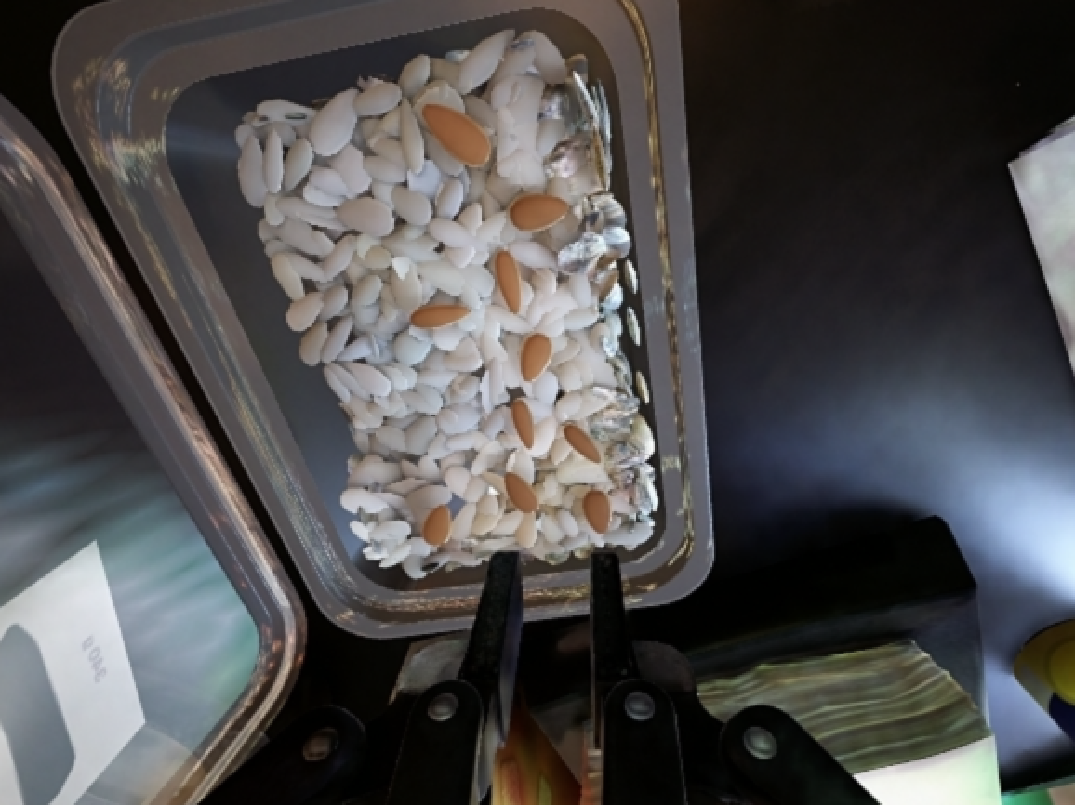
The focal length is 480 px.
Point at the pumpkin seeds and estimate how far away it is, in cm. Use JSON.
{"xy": [333, 212], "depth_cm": 13.8}
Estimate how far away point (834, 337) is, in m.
0.193
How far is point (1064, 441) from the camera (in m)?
0.213
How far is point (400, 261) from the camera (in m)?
0.136
